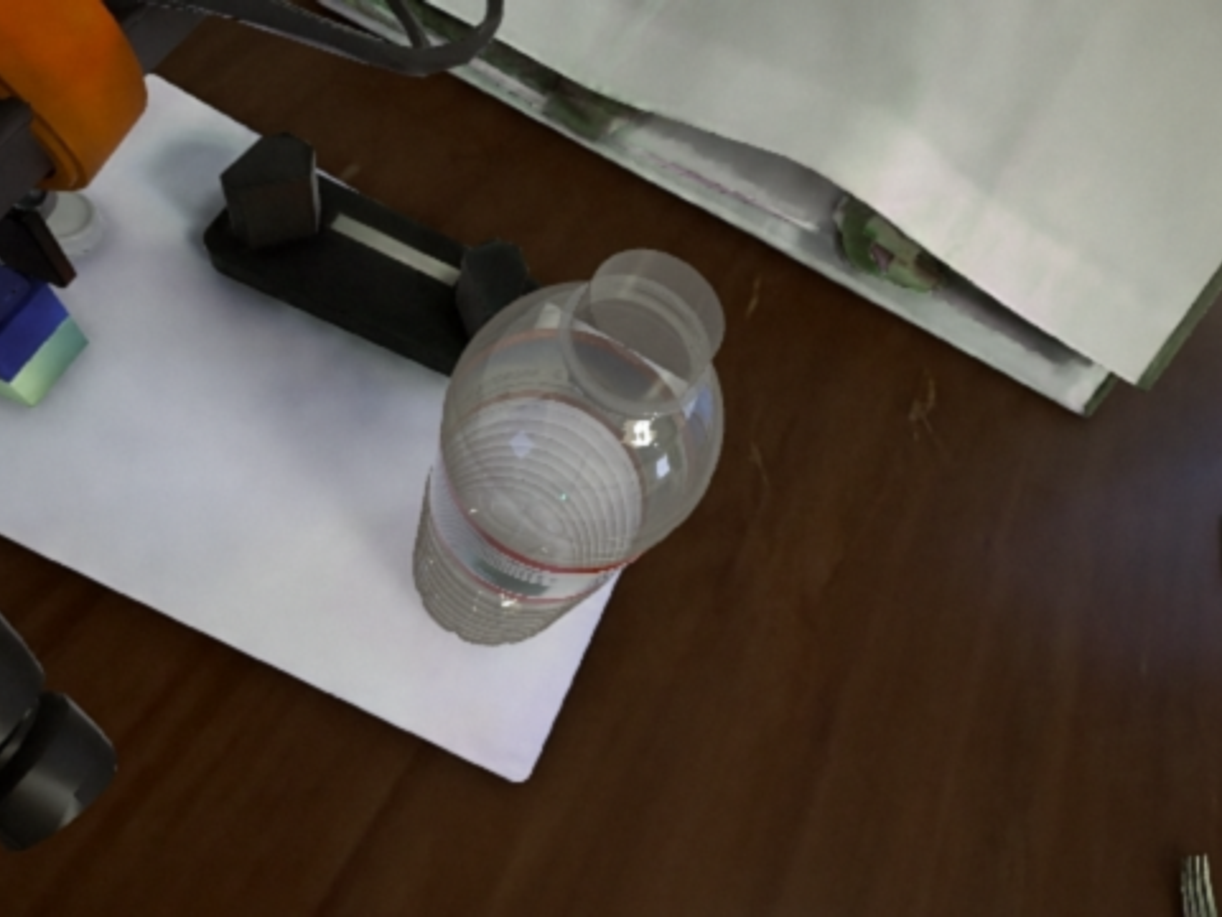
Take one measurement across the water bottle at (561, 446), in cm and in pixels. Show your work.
True span ≈ 5.7 cm
Opposite edges: (442, 420), (709, 479)
Apparent span = sqrt((709 - 442)^2 + (479 - 420)^2) = 273 px
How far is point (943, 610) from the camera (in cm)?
36.1
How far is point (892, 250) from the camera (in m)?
0.405
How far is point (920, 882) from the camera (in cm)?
30.2
